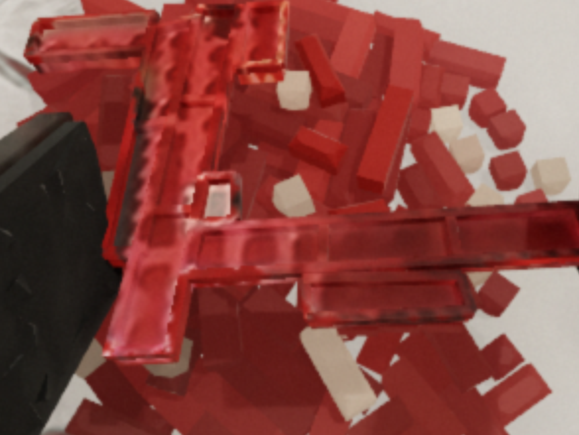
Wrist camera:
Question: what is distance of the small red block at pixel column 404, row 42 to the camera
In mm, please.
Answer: 123 millimeters

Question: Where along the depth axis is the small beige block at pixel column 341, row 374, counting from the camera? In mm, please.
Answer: 99 millimeters

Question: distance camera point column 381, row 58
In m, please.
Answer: 0.129 meters

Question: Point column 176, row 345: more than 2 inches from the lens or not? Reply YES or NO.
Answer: YES

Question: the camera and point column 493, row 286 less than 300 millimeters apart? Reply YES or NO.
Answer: YES

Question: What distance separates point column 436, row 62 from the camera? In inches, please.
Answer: 5.0 inches

